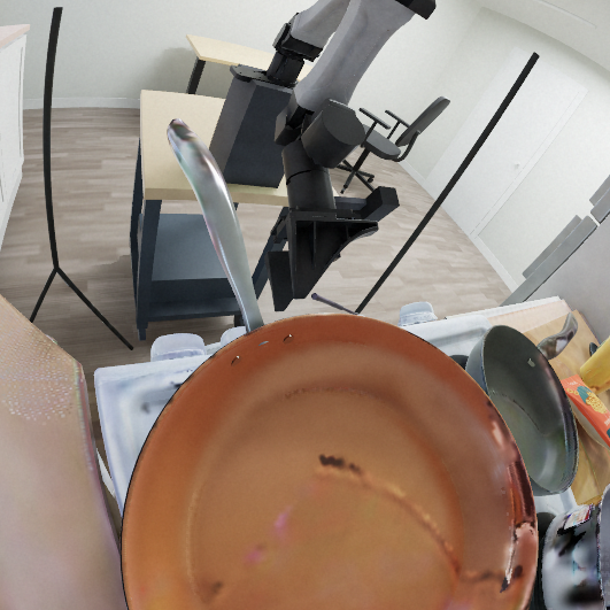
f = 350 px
The saucepan at (593, 550) and the spot at pixel (277, 361) sit about 14 in from each other.
From the viewpoint of this photo, the saucepan at (593, 550) is 7 in away.
The spot at pixel (125, 186) lies at a distance from the spot at pixel (314, 570) of about 80 in.
From the viewpoint of this photo, the spot at pixel (125, 186) is 67 in away.
From the camera, the spot at pixel (206, 201) is more distant than the frying pan at (252, 573) by 2 in.
In this image, the depth of the spot at pixel (396, 300) is roughly 80 in.
The spot at pixel (314, 570) sits 7 in from the camera.
